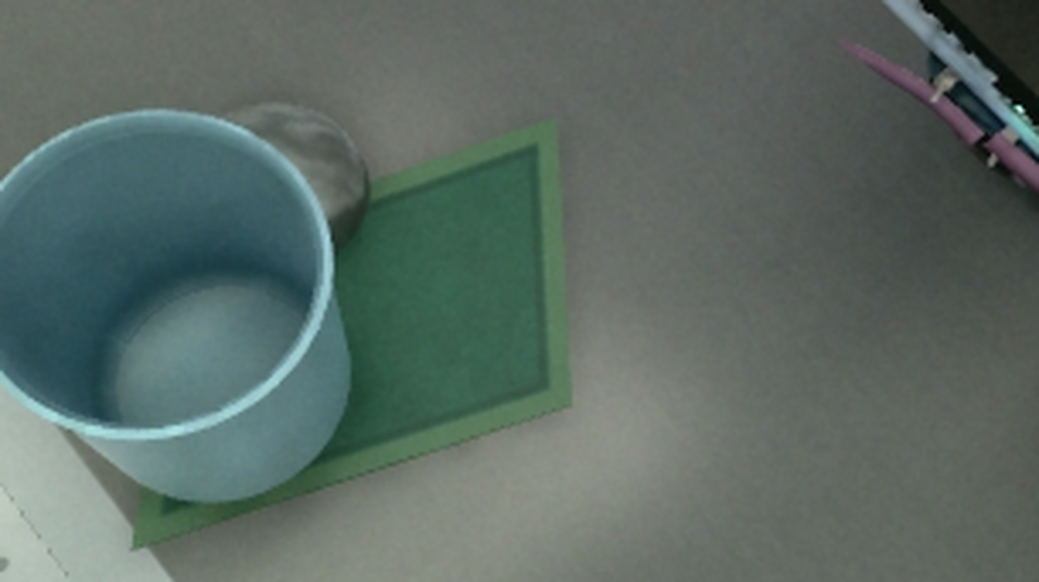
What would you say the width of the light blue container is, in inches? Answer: 4.1 inches
